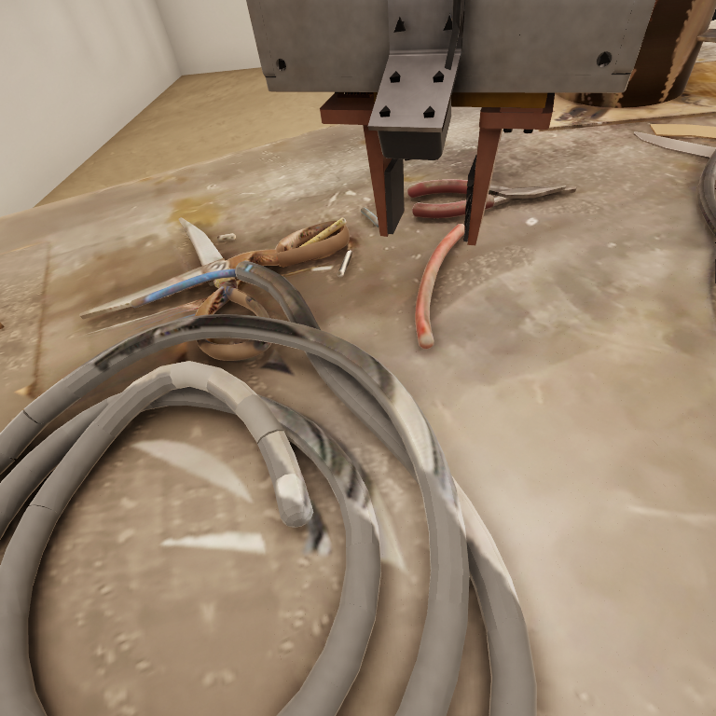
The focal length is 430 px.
The red handled pliers at (x=504, y=194): more than 20 cm from the lens or not? True or false?
True
The point at (x=179, y=564): more than 34 cm from the lens or not? True or false?
False
The beige strip at (x=677, y=128): more than 80 cm from the lens or not? True or false?
False
The point at (x=431, y=636): more than 10 cm from the lens or not? True or false?
True
The grey knife blade at (x=685, y=148): more than 16 cm from the lens or not? True or false?
True
The point at (x=494, y=574): more than 6 cm from the lens or not? True or false?
True
